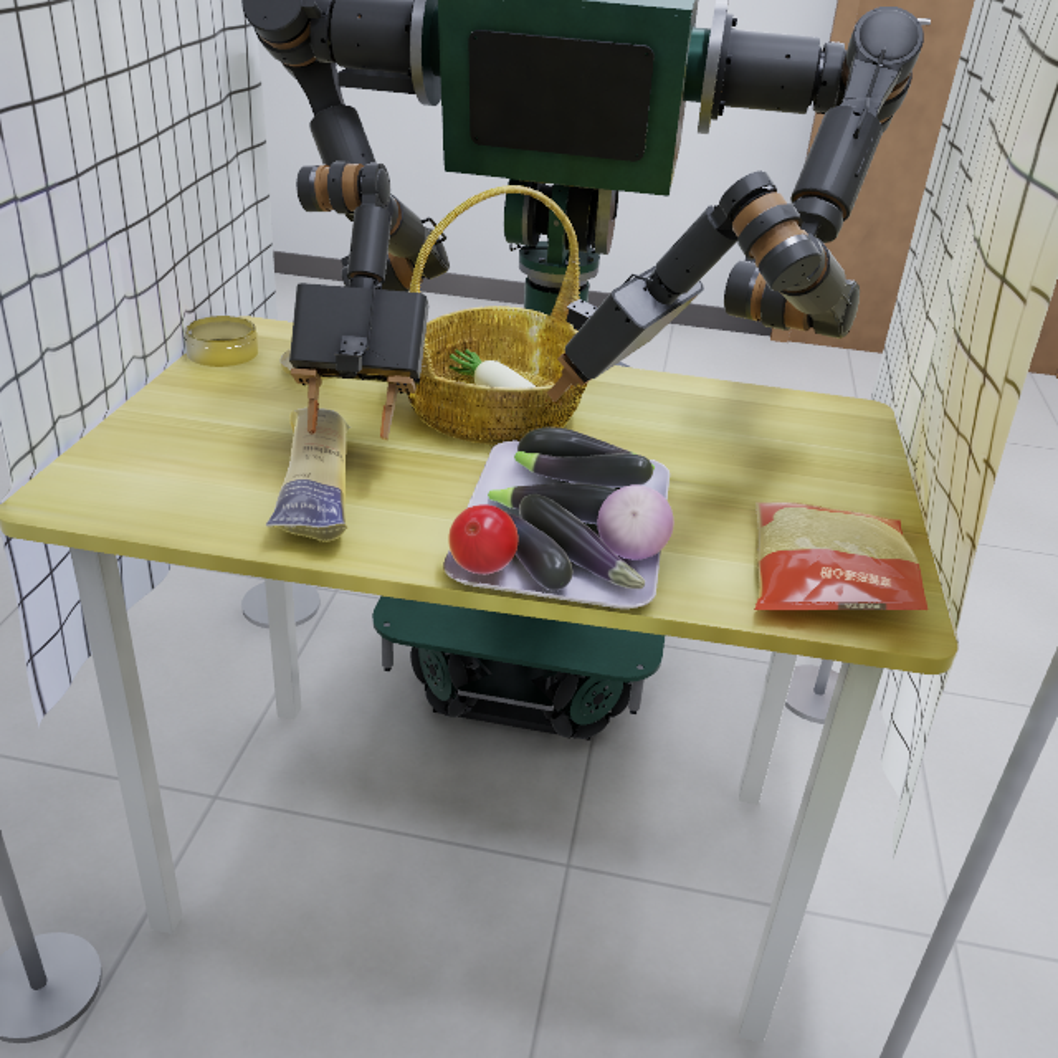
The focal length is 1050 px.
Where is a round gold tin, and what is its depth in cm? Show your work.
Pixel: (238, 346)
Endpoints: (185, 341), (257, 341)
Apparent size = 257 - 185 = 72 px
Real size ≈ 9.6 cm
Depth = focal length × real size / apparent size = 1050 × 9.6 / 72 = 140.0 cm
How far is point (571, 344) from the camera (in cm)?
104.2
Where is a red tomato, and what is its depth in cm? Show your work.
Pixel: (478, 538)
Endpoints: (448, 538), (517, 538)
Apparent size = 517 - 448 = 69 px
Real size ≈ 6.8 cm
Depth = focal length × real size / apparent size = 1050 × 6.8 / 69 = 103.5 cm
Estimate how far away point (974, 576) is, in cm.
245.3
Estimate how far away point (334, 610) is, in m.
2.193
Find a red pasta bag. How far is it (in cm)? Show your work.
Pixel: (829, 557)
Endpoints: (757, 556), (915, 556)
Apparent size = 915 - 757 = 158 px
Real size ≈ 16.2 cm
Depth = focal length × real size / apparent size = 1050 × 16.2 / 158 = 107.7 cm
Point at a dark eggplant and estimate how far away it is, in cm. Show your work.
Pixel: (543, 465)
Endpoints: (527, 468), (652, 470)
Apparent size = √((652 - 527)² + (470 - 468)²) = 125 px
Real size ≈ 14.5 cm
Depth = focal length × real size / apparent size = 1050 × 14.5 / 125 = 121.8 cm
